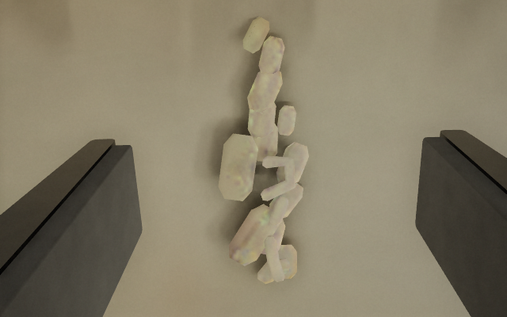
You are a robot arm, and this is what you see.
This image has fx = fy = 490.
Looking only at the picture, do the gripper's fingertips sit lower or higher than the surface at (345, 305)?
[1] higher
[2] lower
1
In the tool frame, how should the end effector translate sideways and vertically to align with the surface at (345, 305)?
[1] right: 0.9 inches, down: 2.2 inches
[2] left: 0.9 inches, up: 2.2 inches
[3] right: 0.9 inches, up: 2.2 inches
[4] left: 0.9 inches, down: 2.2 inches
1
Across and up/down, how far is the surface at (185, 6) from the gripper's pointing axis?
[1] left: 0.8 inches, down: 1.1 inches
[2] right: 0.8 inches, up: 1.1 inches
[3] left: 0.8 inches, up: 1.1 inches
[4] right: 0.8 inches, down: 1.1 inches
3
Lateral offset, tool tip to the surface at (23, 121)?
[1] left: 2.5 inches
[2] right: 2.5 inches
1
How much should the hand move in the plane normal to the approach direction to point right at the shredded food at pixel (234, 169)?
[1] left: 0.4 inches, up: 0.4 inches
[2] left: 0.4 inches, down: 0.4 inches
2
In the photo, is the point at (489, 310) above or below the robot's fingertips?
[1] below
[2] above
1
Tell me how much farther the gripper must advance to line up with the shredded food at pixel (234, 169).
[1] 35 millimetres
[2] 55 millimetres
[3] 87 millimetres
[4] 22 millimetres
1
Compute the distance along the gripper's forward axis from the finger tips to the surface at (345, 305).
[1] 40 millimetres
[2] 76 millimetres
1
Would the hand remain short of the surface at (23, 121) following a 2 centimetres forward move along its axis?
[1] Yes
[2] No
1
